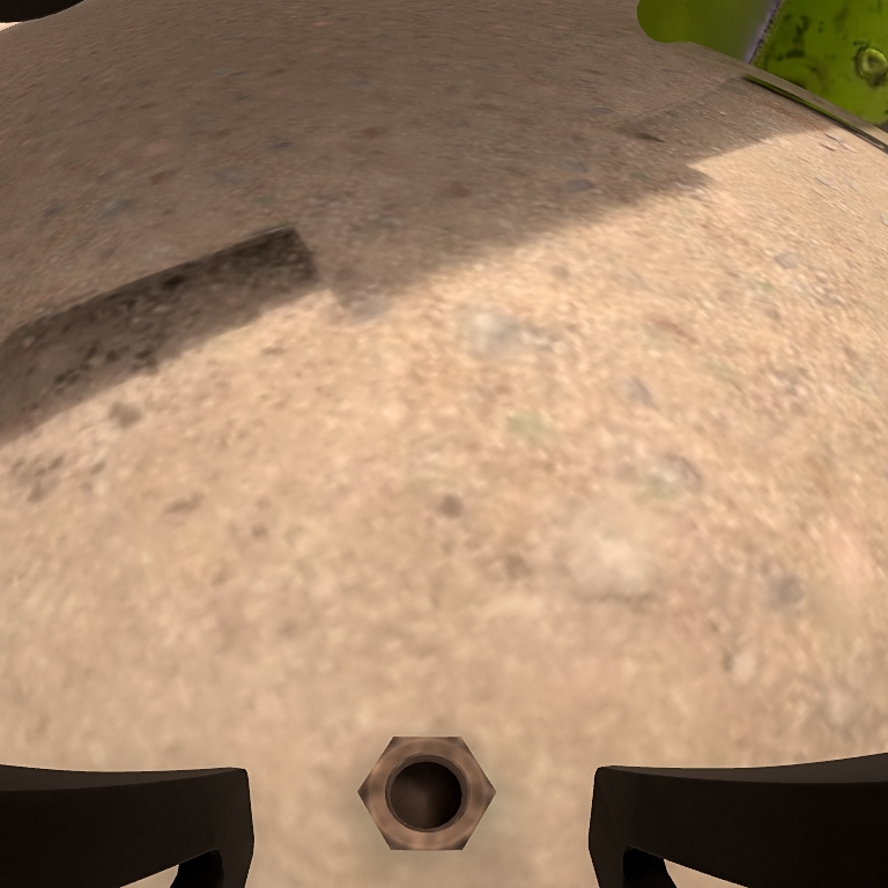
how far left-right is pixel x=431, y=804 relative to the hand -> Roughly 0.002m to the right for pixel x=431, y=804.
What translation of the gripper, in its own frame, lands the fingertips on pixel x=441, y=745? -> Travel 0.003m to the right, 0.007m up and 0.012m forward.
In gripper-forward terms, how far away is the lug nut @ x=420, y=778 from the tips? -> I'd say 0.018m.
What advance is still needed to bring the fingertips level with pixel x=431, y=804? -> 0.015m from the fingertips.
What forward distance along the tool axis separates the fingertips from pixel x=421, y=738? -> Something like 0.015m.
